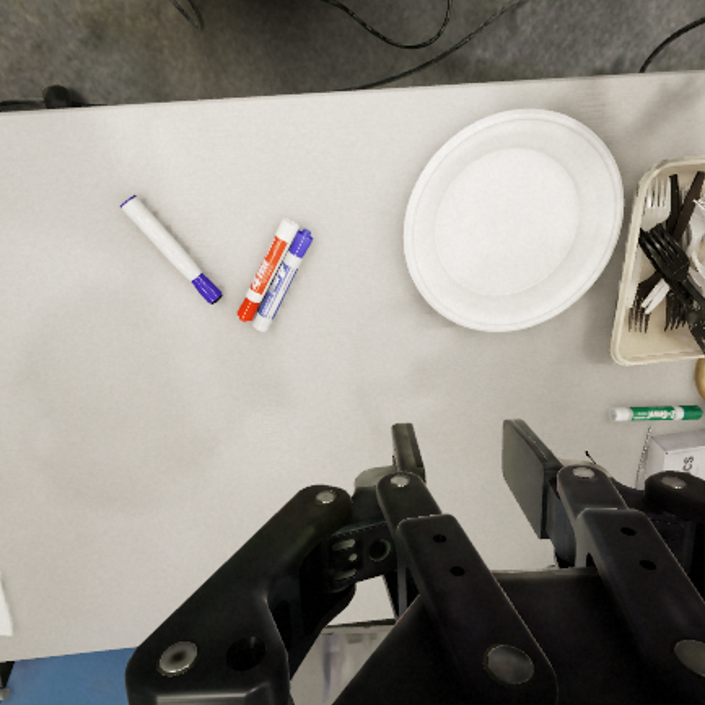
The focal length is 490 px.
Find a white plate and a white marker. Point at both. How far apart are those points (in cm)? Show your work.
White plate: pixel (546, 199), depth ~ 50.7 cm
White marker: pixel (150, 225), depth ~ 47.3 cm
Offset in the image plane ~ 40.0 cm
Depth offset = 50.7 - 47.3 = 3.4 cm
Total distance = sqrt(offset in the image plane**2 + depth offset**2) = sqrt(40.0**2 + 3.4**2) = 40.1 cm
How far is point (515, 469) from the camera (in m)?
0.153
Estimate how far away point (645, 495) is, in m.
0.116
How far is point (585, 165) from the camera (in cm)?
47.8
